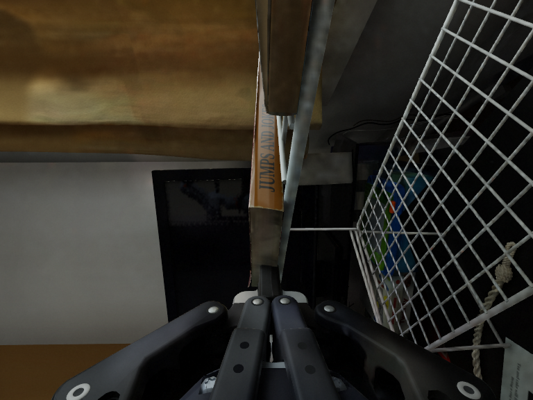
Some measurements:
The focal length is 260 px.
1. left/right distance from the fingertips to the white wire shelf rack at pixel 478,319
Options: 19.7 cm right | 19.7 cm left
19.7 cm right
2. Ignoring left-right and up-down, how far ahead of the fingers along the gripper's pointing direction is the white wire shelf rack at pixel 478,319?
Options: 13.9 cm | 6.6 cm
6.6 cm
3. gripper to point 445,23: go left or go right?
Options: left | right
right
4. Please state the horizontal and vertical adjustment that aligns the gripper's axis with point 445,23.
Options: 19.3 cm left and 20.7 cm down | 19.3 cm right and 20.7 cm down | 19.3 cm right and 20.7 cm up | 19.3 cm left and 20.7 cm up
19.3 cm right and 20.7 cm up
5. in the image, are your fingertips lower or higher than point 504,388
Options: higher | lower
higher
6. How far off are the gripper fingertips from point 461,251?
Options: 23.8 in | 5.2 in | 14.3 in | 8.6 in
8.6 in
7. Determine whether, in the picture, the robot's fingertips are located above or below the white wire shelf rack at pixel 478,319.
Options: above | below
above
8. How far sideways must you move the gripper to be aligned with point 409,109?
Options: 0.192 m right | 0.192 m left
0.192 m right
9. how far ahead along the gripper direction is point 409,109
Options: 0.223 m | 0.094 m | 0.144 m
0.223 m
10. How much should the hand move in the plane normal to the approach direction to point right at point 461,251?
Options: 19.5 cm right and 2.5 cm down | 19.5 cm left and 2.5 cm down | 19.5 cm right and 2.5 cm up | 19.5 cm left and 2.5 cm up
19.5 cm right and 2.5 cm down
